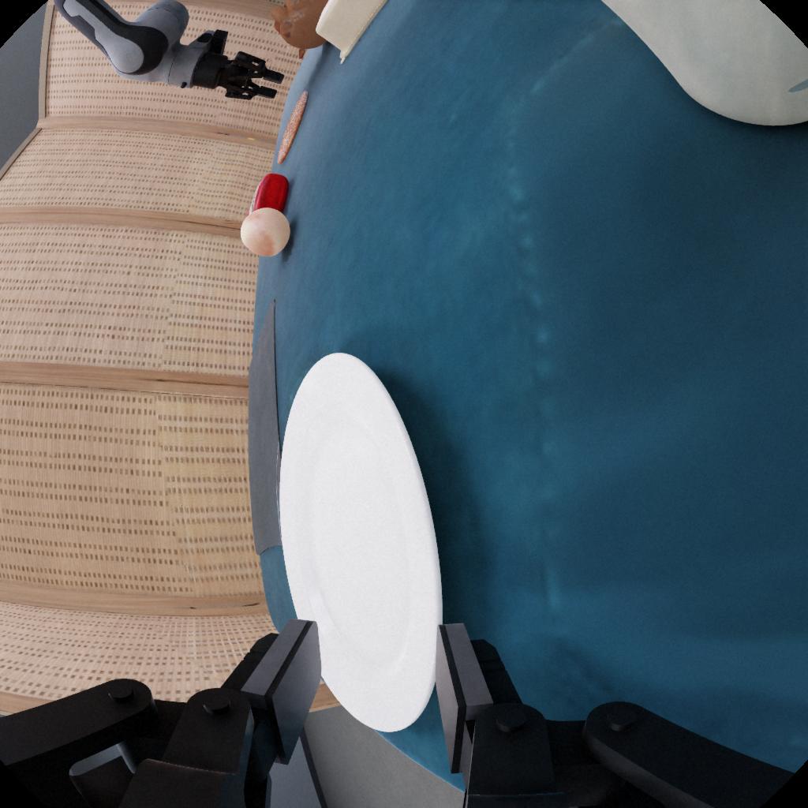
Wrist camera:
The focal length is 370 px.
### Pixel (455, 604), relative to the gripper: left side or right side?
right

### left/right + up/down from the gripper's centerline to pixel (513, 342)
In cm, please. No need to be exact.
right by 4 centimeters, up by 9 centimeters

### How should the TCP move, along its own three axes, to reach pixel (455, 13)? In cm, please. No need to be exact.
right by 4 centimeters, up by 31 centimeters, forward by 3 centimeters

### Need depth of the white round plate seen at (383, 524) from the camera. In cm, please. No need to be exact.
16 centimeters

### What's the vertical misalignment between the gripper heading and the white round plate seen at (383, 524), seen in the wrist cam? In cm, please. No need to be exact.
up by 2 centimeters

